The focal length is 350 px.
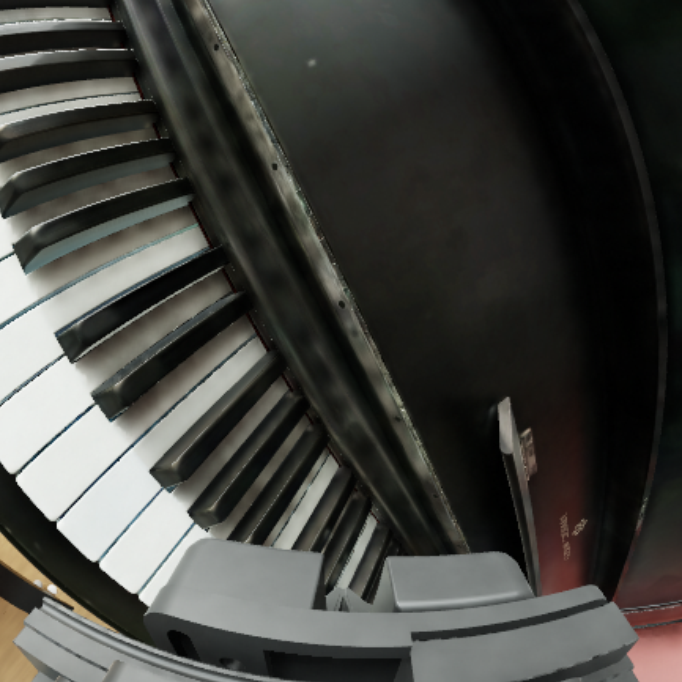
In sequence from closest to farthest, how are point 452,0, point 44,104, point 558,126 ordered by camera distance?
point 44,104, point 452,0, point 558,126

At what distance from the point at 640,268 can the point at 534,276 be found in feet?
0.247

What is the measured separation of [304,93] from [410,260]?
0.095 metres

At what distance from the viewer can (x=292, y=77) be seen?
0.428 ft

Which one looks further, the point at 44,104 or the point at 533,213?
the point at 533,213

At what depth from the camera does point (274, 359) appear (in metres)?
0.193

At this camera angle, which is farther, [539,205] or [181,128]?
[539,205]

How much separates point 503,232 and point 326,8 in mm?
149

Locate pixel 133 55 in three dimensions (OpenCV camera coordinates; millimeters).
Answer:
(-120, -160, 129)

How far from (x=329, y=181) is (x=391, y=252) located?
44 millimetres

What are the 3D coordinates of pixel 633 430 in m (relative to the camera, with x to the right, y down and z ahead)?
(0.243, 0.076, 0.216)

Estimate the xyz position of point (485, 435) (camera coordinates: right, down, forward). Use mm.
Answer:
(89, 59, 201)

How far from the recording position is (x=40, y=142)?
0.098m

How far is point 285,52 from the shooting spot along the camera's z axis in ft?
0.411

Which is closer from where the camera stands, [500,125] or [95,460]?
[95,460]

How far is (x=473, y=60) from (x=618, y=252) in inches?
5.76

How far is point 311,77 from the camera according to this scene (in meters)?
0.131

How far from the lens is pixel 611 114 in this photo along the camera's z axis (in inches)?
4.80

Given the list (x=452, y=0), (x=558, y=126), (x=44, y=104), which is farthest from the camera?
(x=558, y=126)

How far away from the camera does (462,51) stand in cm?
13.7

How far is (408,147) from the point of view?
14.5 cm

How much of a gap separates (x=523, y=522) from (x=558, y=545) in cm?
16.8

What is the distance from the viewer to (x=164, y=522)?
0.129 meters
